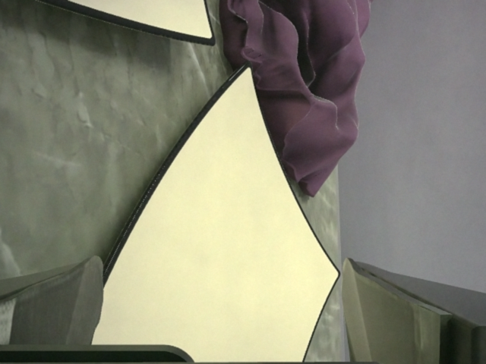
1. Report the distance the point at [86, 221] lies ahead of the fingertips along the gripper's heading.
Approximately 111 millimeters.
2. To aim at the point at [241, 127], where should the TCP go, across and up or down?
Right by 5 millimeters, then up by 79 millimeters.
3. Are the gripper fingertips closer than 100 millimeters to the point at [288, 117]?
No.
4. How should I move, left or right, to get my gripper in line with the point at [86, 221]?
Left.
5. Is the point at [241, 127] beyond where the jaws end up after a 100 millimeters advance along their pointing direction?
Yes.
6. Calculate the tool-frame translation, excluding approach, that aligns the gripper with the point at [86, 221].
Left by 69 millimeters, then up by 23 millimeters.
